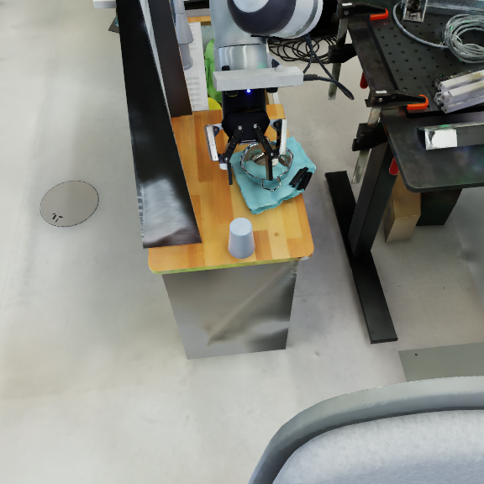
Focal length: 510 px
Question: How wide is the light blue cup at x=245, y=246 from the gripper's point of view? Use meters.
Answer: 0.042 m

